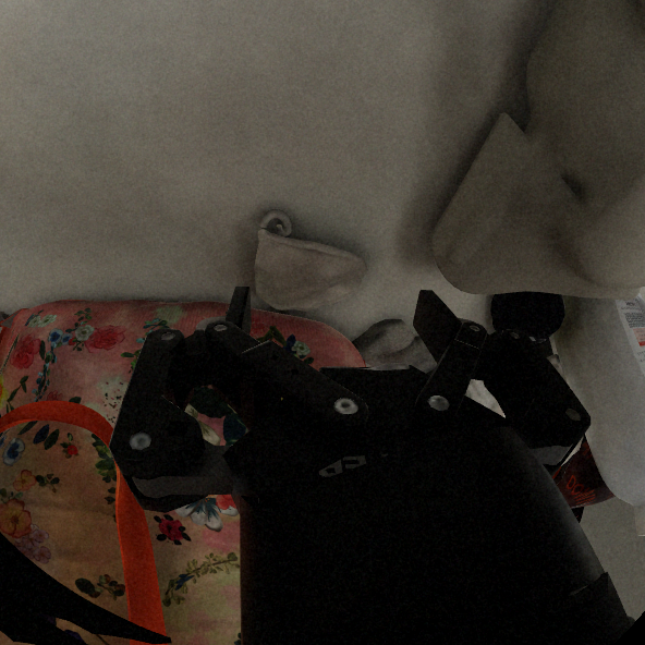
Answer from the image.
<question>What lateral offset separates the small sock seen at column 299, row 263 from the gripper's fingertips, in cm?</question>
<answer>left: 1.6 cm</answer>
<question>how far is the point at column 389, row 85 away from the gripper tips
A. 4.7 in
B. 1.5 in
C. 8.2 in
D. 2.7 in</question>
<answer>A.</answer>
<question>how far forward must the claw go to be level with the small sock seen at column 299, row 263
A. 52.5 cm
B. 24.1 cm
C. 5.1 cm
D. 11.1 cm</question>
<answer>C.</answer>
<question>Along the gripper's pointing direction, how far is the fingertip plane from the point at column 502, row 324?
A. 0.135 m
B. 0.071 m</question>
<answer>B.</answer>
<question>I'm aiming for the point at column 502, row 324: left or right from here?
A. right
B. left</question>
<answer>A.</answer>
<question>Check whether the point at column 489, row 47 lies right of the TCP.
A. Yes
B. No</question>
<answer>A.</answer>
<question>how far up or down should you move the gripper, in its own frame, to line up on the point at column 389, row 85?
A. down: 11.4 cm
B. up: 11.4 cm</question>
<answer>B.</answer>
